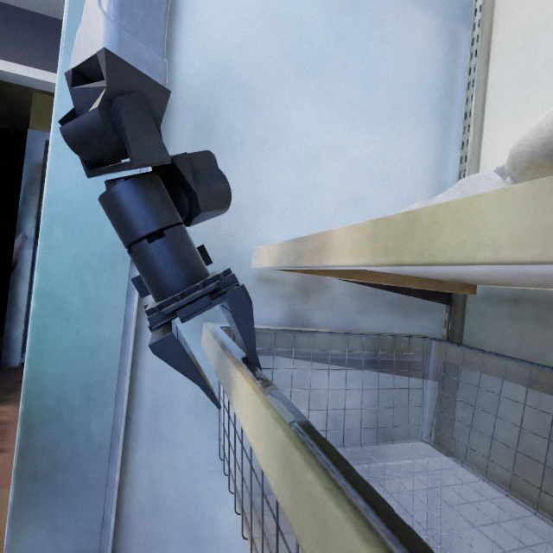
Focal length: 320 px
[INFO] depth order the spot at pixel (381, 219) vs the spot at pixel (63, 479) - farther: spot at pixel (63, 479)
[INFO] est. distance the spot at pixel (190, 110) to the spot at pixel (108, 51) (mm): 333
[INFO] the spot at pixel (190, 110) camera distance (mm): 544
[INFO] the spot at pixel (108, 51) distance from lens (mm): 233
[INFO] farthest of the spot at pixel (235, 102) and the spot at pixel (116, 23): spot at pixel (235, 102)
